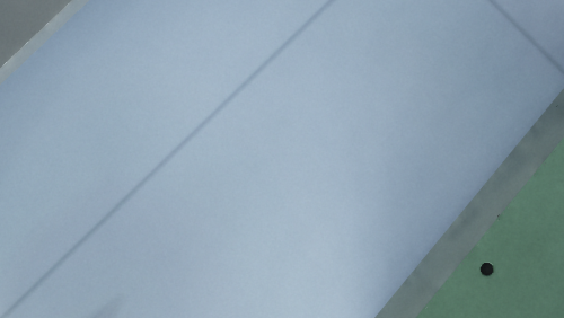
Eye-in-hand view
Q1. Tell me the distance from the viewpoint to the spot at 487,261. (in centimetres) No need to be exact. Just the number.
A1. 83

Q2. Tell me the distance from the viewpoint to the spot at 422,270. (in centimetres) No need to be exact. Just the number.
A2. 102

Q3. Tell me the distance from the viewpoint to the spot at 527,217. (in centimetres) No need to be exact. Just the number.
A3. 83

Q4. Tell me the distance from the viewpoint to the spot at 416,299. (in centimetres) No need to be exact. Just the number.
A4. 90

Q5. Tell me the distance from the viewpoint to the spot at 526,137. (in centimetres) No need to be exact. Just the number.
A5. 108

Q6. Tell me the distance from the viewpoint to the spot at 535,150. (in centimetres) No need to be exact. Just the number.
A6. 93

